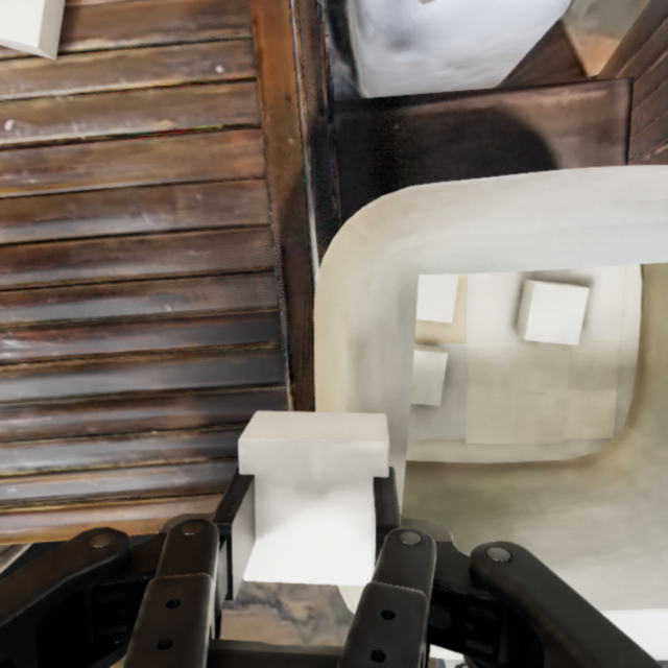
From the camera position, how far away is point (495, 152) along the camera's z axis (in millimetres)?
565

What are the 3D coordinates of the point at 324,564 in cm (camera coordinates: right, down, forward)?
(-0.3, 7.1, 15.4)

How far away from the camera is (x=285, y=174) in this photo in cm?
40.5

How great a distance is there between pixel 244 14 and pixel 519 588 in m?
0.43

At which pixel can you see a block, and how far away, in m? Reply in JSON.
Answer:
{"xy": [299, 478], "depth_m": 0.149}

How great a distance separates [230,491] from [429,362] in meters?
0.31

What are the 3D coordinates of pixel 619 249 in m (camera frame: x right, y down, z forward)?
(0.113, -0.033, 0.199)

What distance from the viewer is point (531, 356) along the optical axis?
1.460ft

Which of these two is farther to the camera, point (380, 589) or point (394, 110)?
point (394, 110)

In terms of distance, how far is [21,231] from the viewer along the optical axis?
42.0 centimetres

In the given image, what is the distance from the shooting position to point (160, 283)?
0.43 meters

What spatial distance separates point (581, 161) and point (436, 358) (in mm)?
318

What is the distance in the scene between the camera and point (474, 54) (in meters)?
0.67

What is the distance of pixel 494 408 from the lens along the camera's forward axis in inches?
17.95

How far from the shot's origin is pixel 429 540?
114 millimetres

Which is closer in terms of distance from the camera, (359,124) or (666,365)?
(666,365)

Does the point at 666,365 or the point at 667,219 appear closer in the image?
the point at 667,219

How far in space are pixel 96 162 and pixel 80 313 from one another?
0.13 m
